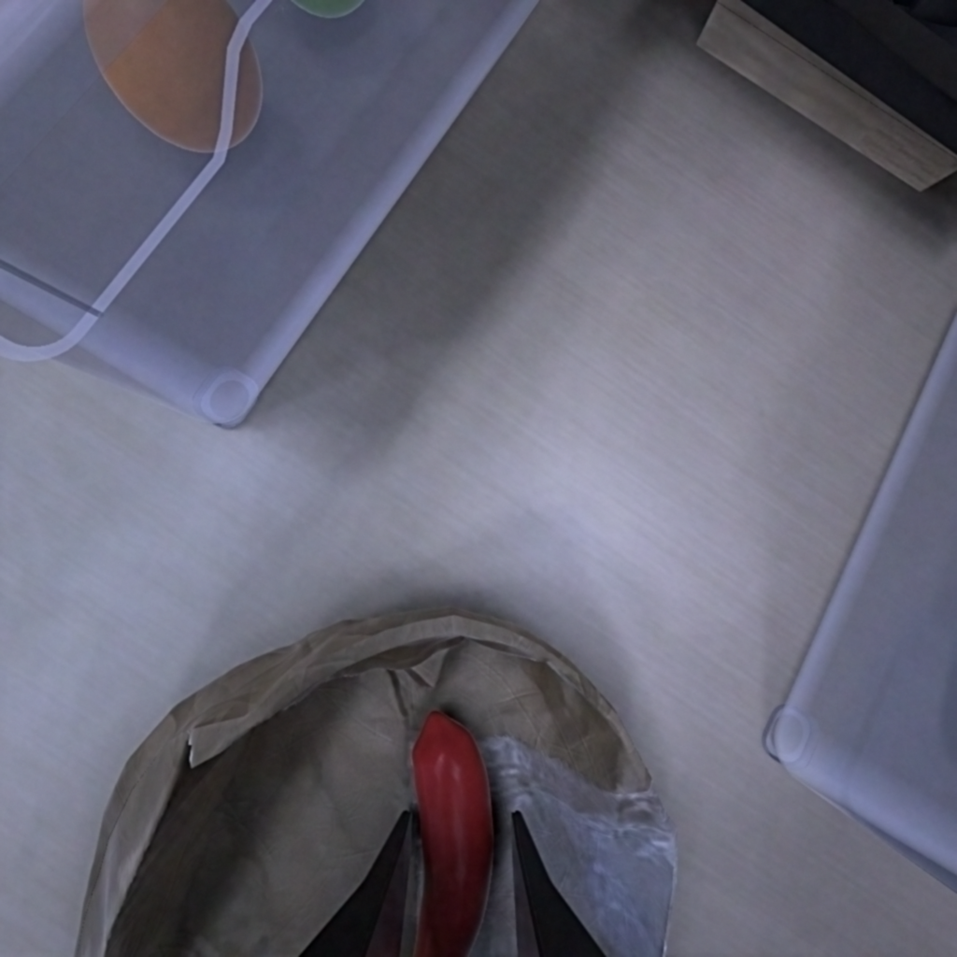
- In 3D, how far are the fingertips from the point at (x=604, y=424)?
[a] 72 mm [b] 285 mm [c] 143 mm [d] 566 mm
- c
- In 3D, how far are the fingertips from the point at (x=763, y=175)?
[a] 274 mm [b] 517 mm
- a
- In 3D, how far are the fingertips from the point at (x=592, y=527)?
[a] 1032 mm [b] 226 mm [c] 106 mm [d] 483 mm
- c
